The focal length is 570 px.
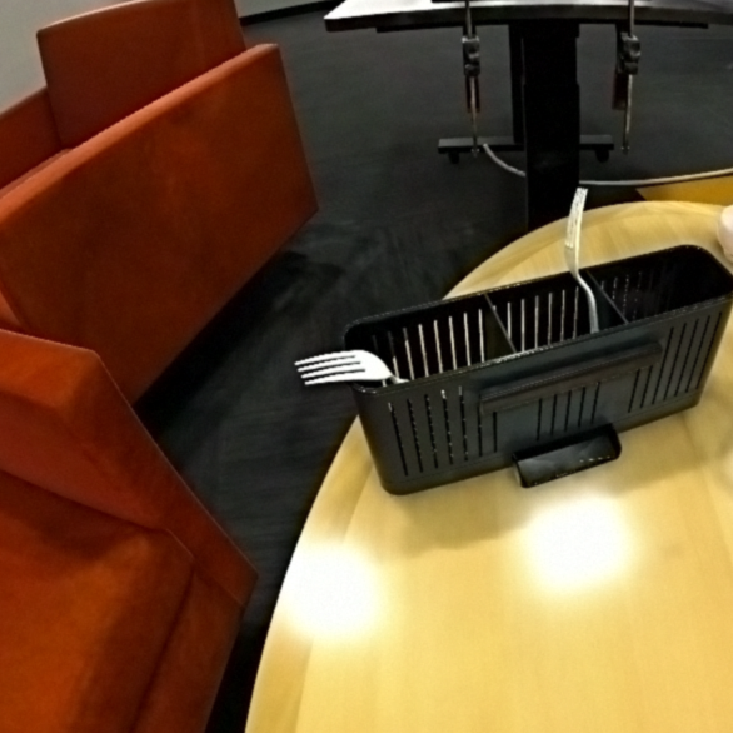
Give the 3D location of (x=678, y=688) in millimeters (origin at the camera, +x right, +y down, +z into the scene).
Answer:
(169, 193, 258)

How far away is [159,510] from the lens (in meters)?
0.544

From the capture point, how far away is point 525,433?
1.185 feet

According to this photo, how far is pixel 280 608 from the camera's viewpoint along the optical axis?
13.59 inches

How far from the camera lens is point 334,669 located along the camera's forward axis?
12.27 inches

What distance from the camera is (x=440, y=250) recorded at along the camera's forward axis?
1.522 metres

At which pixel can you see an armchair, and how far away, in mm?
(89, 232), 864 mm

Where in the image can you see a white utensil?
(372, 369)

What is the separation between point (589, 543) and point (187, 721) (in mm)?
530

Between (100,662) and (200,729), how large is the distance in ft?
0.781

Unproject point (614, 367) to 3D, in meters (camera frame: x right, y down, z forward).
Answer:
(0.148, 0.003, 0.319)

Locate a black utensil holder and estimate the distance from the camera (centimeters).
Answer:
(638,359), 31.9 centimeters

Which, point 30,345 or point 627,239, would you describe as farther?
point 627,239

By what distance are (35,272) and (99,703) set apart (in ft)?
2.107

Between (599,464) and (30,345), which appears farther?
(30,345)

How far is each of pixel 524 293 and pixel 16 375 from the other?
0.418m

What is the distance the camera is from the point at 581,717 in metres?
0.263

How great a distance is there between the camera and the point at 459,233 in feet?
5.145

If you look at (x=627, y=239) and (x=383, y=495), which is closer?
(x=383, y=495)

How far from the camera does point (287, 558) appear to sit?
3.157 feet
